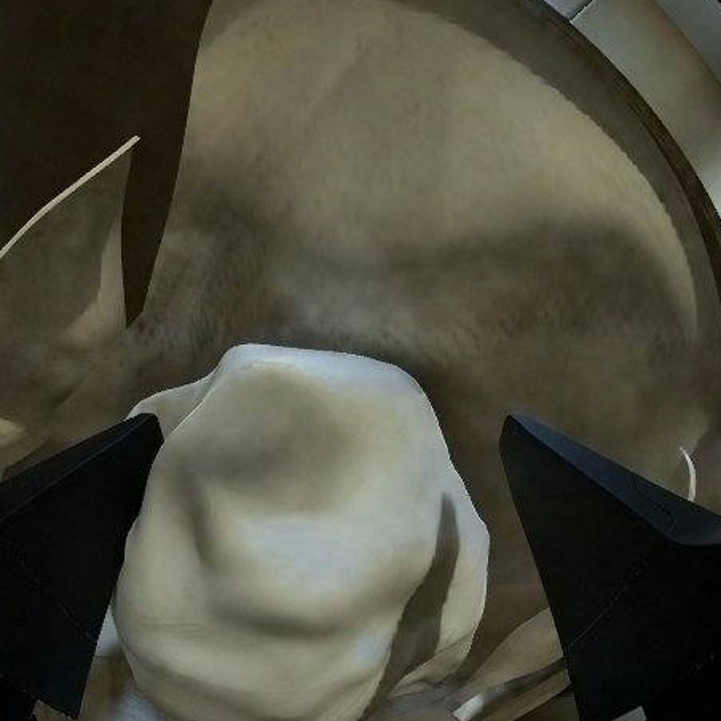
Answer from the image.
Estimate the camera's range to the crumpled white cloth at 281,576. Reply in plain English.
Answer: The crumpled white cloth at 281,576 has a depth from the camera of 5.7cm.
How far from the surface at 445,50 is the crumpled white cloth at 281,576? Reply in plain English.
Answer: The crumpled white cloth at 281,576 and the surface at 445,50 sit about 12.8cm from each other.
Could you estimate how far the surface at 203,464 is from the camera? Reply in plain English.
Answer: The camera is separated from the surface at 203,464 by 6.0cm.
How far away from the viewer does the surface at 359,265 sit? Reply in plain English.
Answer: The surface at 359,265 sits 8.2cm from the camera.
